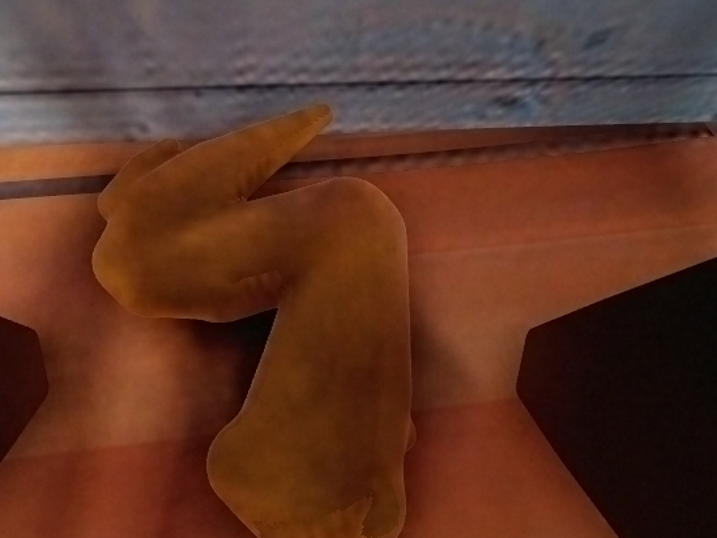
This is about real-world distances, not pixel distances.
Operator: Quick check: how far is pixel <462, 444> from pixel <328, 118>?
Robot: Straight line: 5.9 cm.
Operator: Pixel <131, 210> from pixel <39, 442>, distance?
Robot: Roughly 4.1 cm.
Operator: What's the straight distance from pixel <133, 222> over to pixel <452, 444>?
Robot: Estimated: 6.2 cm.
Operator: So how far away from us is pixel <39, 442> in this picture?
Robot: Looks like 7.4 cm.
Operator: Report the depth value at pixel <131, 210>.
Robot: 7.2 cm, roughly.
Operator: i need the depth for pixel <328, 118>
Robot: It's roughly 8.6 cm from the lens.
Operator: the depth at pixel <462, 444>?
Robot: 8.4 cm or so.
